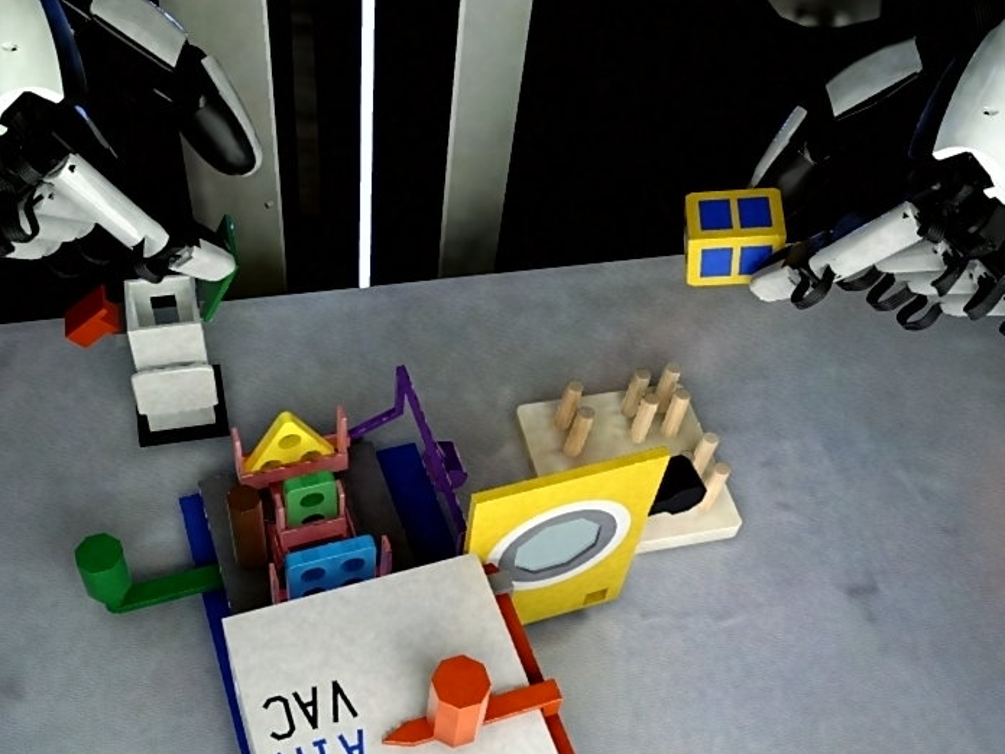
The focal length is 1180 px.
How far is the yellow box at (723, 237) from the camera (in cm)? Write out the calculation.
Physical span ≈ 4.4 cm
Endpoints: (684, 239), (786, 234)
Span in pixels = √((786 − 684)² + (239 − 234)²) = 102 px
Distance = focal length × physical span ÷ span in pixels = 1180 × 4.4 ÷ 102 = 50.9 cm
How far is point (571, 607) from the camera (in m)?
0.63
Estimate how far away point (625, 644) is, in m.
0.64
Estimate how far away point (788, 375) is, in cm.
75.8
